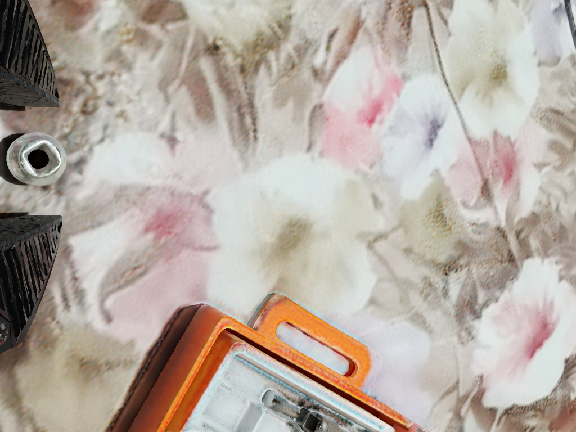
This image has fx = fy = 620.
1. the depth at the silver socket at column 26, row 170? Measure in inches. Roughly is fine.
7 in
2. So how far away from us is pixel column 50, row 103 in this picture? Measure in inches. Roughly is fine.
7 in
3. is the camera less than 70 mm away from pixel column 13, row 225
nope
